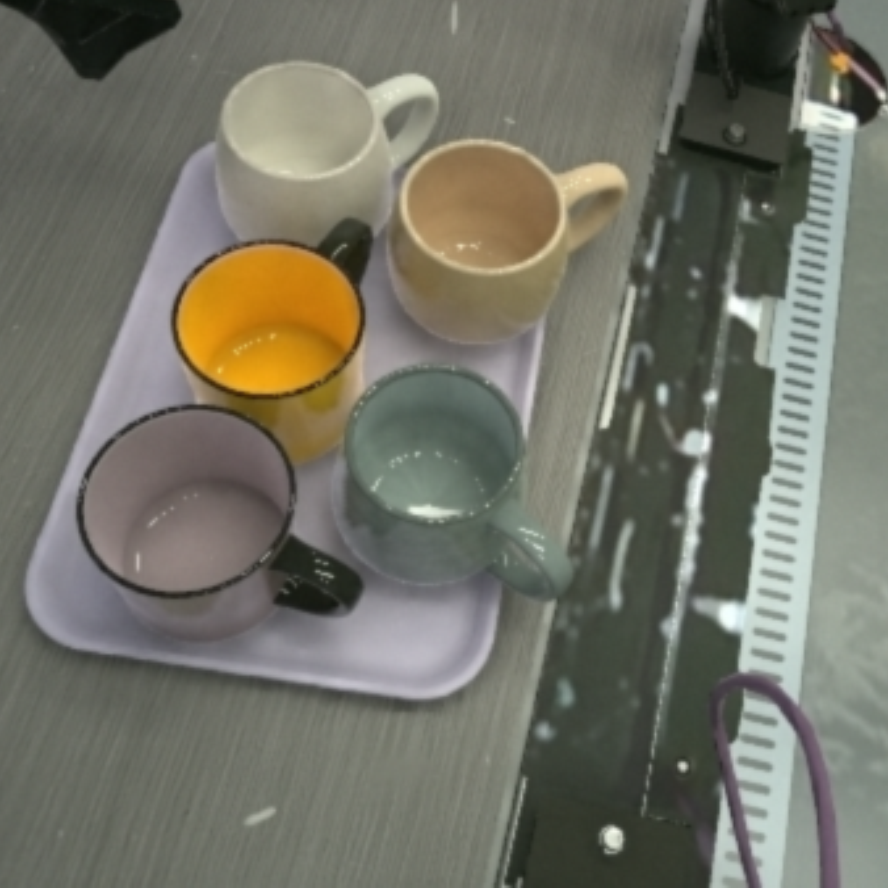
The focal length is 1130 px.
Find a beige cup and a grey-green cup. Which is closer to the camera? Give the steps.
Beige cup: at (513, 229), depth ~ 65.5 cm
Grey-green cup: at (403, 466), depth ~ 58.6 cm
Compare the depths: 58.6 < 65.5
Answer: grey-green cup
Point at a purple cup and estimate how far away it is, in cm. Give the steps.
Pixel: (214, 518)
Edge pixels: (136, 418), (259, 623)
Size in pixels = sqrt((259 - 136)**2 + (623 - 418)**2) = 239 px
Physical size ~ 11.1 cm
Depth = focal length * physical size / size in pixels = 1130 * 11.1 / 239 = 52.5 cm
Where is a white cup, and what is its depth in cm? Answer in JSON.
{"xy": [282, 137], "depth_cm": 65.3}
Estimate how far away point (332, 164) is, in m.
0.667
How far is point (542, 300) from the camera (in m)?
0.597
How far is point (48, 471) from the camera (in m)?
0.561
